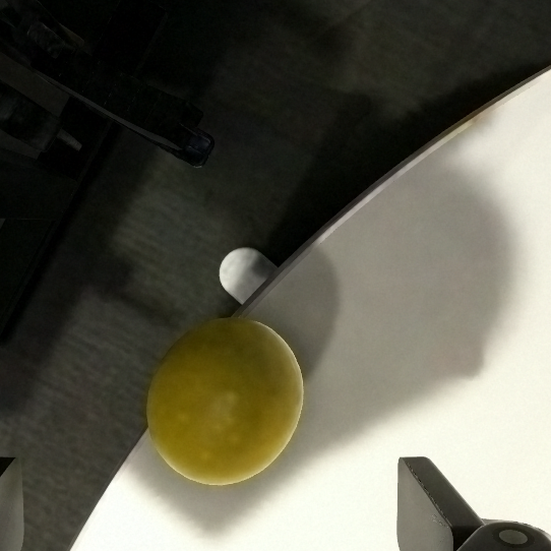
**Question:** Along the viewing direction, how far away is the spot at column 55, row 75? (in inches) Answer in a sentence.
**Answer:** The depth of the spot at column 55, row 75 is 10.5 inches.

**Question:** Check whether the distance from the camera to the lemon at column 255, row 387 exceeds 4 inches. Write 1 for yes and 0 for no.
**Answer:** 1

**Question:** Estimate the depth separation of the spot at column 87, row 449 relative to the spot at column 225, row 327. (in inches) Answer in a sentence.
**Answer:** Compared with the spot at column 225, row 327, the spot at column 87, row 449 is farther from the lens by 30.8 inches.

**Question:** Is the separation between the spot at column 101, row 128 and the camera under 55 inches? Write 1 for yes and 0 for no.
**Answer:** 1

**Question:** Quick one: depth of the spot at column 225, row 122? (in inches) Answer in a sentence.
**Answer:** From the lens, the spot at column 225, row 122 is about 38.4 inches away.

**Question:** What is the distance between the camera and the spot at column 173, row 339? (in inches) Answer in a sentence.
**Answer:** The photo places the spot at column 173, row 339 at a depth of 39.3 inches.

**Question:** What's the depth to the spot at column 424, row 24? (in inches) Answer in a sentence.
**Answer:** The camera is separated from the spot at column 424, row 24 by 38.8 inches.

